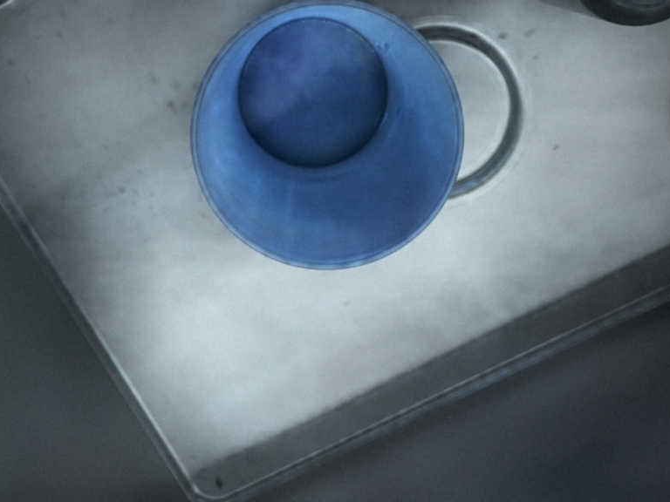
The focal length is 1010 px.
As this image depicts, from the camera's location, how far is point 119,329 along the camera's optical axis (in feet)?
0.839

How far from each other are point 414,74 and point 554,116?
0.055 meters

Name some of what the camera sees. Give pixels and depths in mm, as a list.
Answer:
- blue cup (289, 141): 240 mm

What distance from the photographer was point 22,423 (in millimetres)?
213

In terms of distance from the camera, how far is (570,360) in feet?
0.837

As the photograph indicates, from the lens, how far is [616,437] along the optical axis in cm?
22.4

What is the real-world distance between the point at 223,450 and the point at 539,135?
4.53 inches

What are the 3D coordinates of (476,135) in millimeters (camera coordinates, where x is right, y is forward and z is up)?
(34, 245, 28)

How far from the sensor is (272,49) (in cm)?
23.4

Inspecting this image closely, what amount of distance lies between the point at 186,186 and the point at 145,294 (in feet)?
0.099

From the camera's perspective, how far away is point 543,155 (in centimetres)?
24.7

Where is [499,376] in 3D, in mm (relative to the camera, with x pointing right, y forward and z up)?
(42, 263, -32)

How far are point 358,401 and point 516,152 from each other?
0.249 ft

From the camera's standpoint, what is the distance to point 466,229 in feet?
0.826

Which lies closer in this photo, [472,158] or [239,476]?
[472,158]

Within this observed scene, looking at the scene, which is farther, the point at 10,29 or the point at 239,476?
the point at 239,476

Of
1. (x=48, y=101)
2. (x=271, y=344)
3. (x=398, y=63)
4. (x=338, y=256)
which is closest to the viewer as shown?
(x=338, y=256)

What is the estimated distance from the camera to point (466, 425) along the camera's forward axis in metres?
0.252
